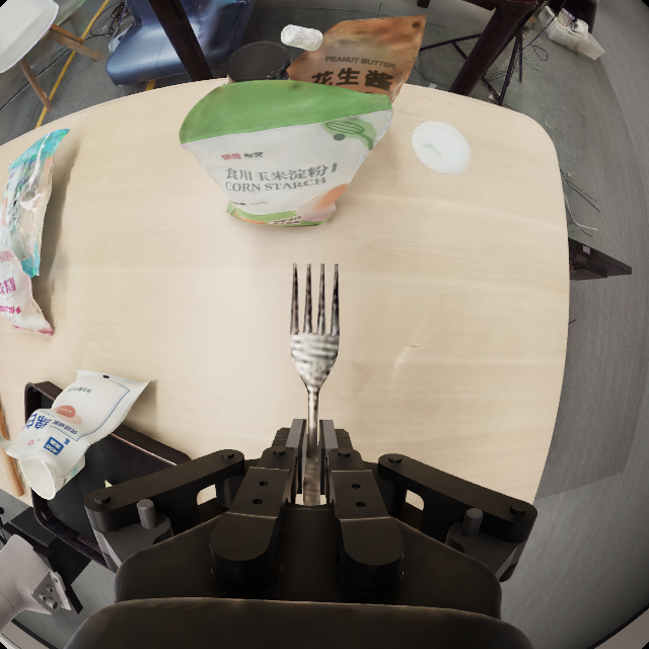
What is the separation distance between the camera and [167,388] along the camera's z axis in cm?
32.7

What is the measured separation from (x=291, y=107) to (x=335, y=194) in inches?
4.61

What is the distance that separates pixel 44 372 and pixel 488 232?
2.063 ft

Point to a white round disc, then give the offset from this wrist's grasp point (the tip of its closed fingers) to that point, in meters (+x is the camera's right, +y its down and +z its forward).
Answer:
[450, 147], offset (0.160, -0.273, 0.174)

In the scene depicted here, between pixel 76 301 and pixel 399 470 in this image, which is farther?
pixel 76 301

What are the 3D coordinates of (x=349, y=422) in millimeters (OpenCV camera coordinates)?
(27, 108, 333)

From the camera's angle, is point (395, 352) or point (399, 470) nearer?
point (399, 470)

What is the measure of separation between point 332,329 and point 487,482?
0.357 m

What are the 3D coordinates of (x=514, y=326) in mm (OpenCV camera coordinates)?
(231, 2, 332)

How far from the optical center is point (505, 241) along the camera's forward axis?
0.327m

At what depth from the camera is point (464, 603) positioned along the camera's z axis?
0.038 meters

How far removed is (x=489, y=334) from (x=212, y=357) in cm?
31.7

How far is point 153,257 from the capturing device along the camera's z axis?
1.049ft

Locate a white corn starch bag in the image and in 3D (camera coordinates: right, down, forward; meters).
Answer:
(286, 128), at (-0.024, -0.125, 0.172)

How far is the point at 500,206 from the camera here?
0.325 m

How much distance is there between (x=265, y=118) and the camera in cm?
15.9

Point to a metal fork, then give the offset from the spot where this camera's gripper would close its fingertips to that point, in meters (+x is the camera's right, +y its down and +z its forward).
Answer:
(307, 356), offset (-0.002, -0.042, 0.003)

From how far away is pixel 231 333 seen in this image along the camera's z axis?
326mm

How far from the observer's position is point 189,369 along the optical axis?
0.327 m
